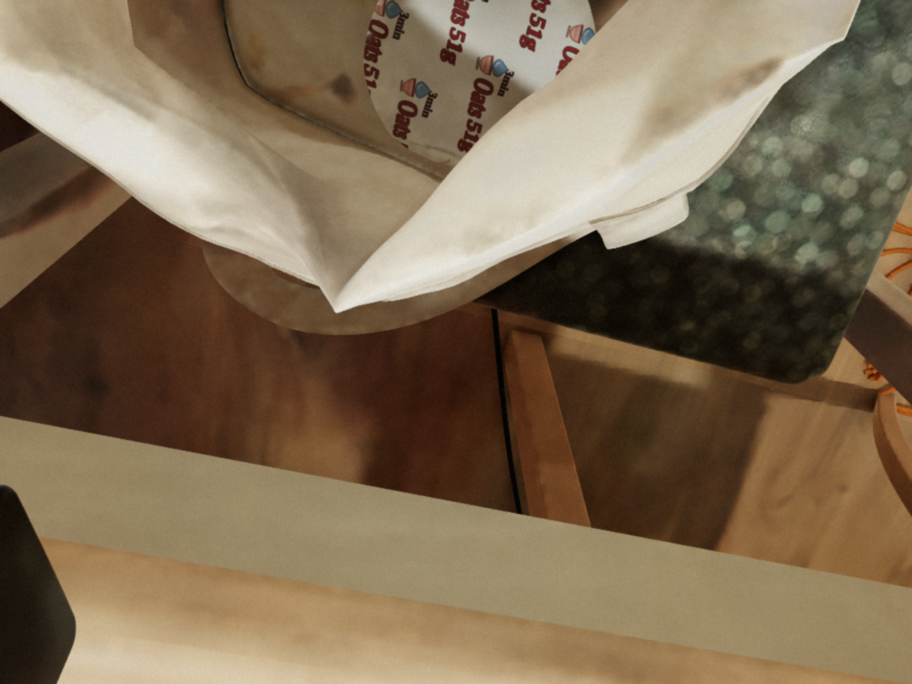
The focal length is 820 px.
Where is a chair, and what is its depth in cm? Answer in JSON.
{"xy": [557, 487], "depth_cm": 73.2}
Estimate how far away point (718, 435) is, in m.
1.089
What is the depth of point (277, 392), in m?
1.046
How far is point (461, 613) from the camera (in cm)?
22.9
